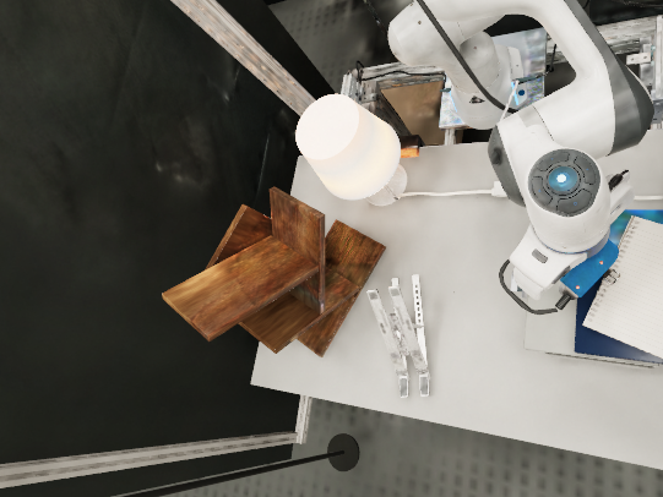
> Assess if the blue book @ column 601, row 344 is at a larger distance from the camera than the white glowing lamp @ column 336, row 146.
Nope
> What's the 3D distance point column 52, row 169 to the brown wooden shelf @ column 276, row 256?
approx 17.3 inches
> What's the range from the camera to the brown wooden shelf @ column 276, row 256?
Roughly 37.6 inches from the viewpoint.
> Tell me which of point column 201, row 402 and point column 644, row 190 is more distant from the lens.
Point column 201, row 402, I'd say.
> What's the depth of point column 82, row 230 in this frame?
The camera is 37.6 inches from point column 82, row 230.
